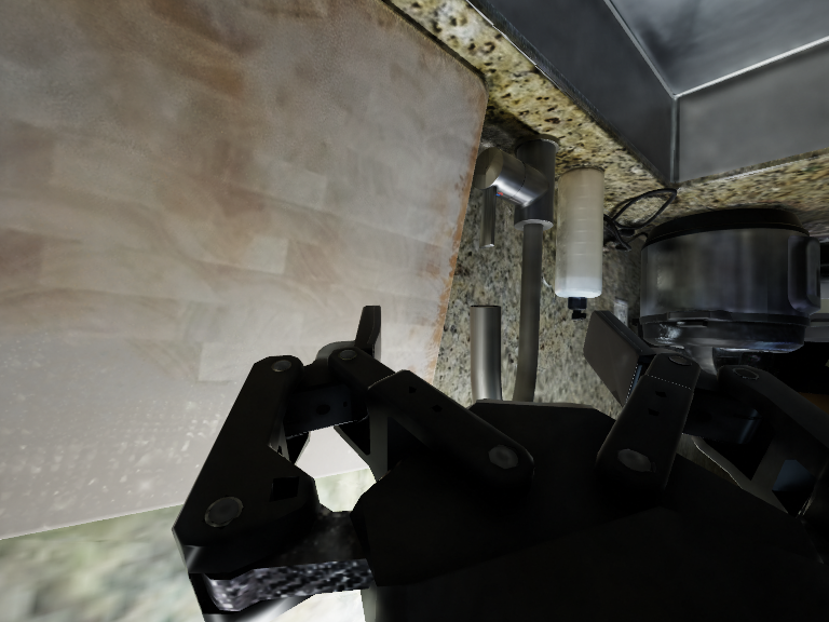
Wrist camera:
**Question:** In the photo, does the white soap bottle @ column 578, row 235 appear to the left of the hand? Reply YES or NO.
**Answer:** NO

**Question:** Estimate the straight-line distance from the gripper tips to the tap faucet @ column 538, row 199. Spell it out.
**Answer:** Thirteen inches

**Question:** In the wrist camera's image, what's the vertical gap between the point at column 96, row 129 and the gripper's pointing direction? Spell it out.
**Answer:** Up three inches

**Question:** Gripper pointing at the tap lever handle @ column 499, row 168 with under 1 inch of offset from its axis? Reply YES or NO.
**Answer:** NO

